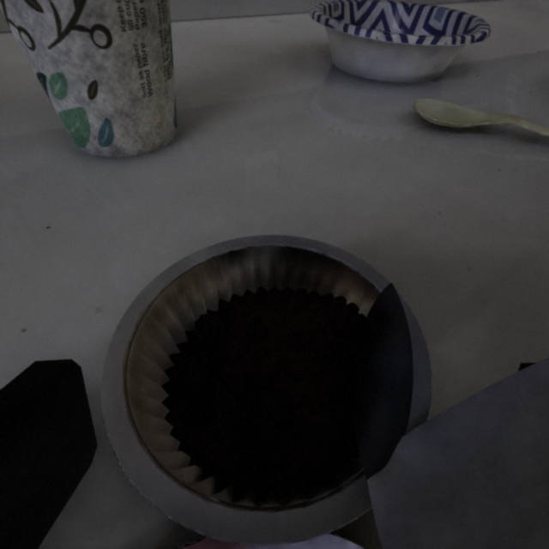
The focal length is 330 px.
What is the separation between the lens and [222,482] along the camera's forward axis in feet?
0.163

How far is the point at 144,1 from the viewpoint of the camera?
141 millimetres

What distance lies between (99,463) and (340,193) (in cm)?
14.1

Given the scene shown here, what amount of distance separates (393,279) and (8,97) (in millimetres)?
284

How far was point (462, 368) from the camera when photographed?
0.101 metres

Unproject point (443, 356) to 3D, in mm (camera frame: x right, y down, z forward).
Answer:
(52, 25, 104)

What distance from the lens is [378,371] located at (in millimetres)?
49

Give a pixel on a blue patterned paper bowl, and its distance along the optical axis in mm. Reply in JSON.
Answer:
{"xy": [417, 45], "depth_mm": 250}

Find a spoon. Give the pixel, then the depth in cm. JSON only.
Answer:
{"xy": [427, 105], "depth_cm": 23.1}

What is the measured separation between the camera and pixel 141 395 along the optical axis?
0.050 metres

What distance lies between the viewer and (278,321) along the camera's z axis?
6.5 centimetres

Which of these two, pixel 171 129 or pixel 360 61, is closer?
pixel 171 129

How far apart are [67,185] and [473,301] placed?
0.604 ft

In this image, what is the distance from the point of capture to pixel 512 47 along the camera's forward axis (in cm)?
38.3

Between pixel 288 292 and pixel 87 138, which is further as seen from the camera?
pixel 87 138

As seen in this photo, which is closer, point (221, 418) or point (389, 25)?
point (221, 418)

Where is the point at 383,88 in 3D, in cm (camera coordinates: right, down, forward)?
(8.9, -15.2, 27.2)

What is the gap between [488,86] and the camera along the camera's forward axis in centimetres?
28.5
